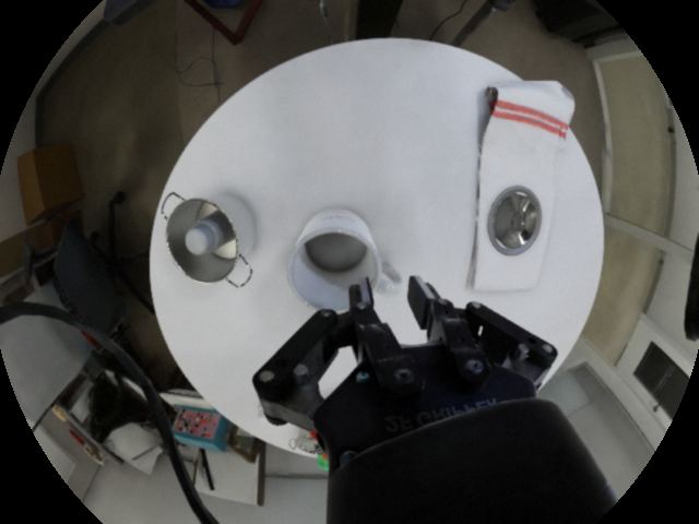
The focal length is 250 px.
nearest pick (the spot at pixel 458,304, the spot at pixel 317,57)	the spot at pixel 317,57
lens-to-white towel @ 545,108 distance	8.1 in
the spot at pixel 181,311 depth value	13.2 in
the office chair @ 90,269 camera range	23.5 in
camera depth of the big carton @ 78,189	32.7 in
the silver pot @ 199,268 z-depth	10.2 in
